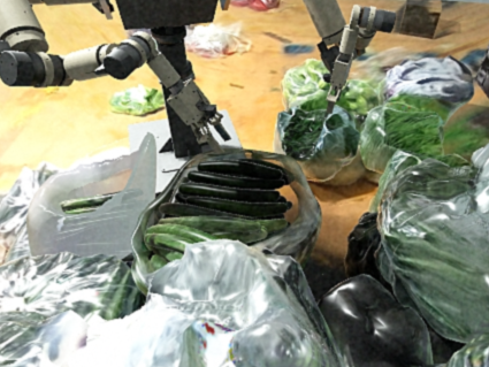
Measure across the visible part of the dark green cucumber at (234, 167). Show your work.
True size ≈ 24.1 cm
Edge pixels: (198, 163), (281, 173)
Apparent size = √((281 − 198)² + (173 − 163)²) = 84 px
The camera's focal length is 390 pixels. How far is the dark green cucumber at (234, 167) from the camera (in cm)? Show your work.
Depth = focal length × true size / apparent size = 390 × 24.1 / 84 = 111.9 cm
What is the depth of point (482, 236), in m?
0.89
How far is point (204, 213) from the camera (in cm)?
99.2
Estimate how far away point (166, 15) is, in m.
1.20
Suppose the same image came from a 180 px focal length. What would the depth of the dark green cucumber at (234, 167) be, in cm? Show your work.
Depth = focal length × true size / apparent size = 180 × 24.1 / 84 = 51.6 cm
